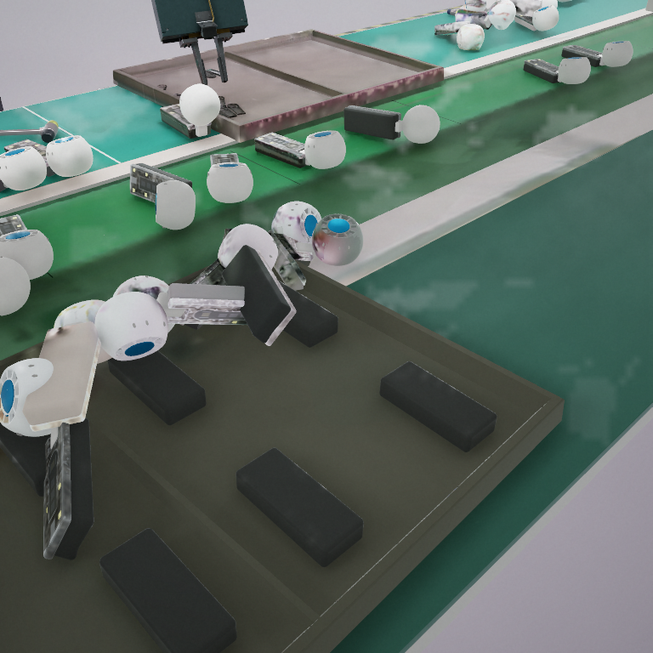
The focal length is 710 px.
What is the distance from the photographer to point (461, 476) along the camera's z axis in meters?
0.59

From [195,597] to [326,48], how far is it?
1454 mm

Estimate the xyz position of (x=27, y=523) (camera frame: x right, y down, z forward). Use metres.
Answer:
(-0.230, 0.152, 0.546)

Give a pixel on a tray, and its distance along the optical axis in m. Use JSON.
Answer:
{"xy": [304, 92], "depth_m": 1.401}

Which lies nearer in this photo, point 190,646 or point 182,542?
point 190,646

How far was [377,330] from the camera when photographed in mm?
760

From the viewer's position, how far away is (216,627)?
454mm

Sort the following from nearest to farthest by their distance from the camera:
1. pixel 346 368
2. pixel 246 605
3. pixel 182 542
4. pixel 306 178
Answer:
pixel 246 605
pixel 182 542
pixel 346 368
pixel 306 178

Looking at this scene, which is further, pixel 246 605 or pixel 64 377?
pixel 64 377

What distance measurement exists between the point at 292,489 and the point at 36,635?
20.0 centimetres

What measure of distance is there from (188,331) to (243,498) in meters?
0.24

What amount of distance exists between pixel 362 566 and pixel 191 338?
1.054ft

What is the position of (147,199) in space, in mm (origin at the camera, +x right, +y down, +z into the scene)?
(-258, -183, 1020)

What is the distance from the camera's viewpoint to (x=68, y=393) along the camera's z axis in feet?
1.81

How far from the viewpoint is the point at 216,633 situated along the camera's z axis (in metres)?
0.45

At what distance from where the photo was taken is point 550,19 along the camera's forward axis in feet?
5.88

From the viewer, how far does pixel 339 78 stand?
4.848ft

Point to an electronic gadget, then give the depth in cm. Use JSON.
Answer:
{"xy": [144, 178], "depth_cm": 101.0}

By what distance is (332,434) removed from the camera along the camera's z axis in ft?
2.07
